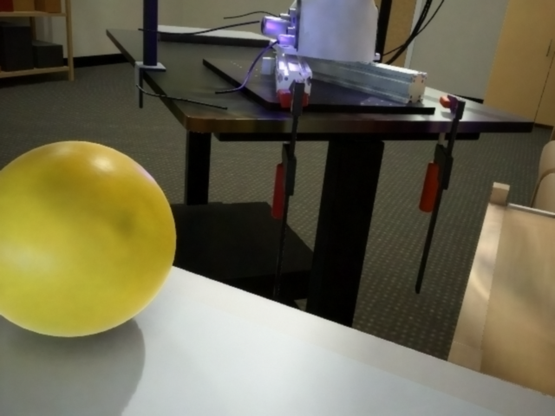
point (242,258) to point (168,207) depth separation (millimetres) = 1221
depth at point (140,210) (millimetres) = 163
point (230,37) compared to point (277,117), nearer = point (277,117)
nearest pick (point (408,43), point (131,178)) = point (131,178)
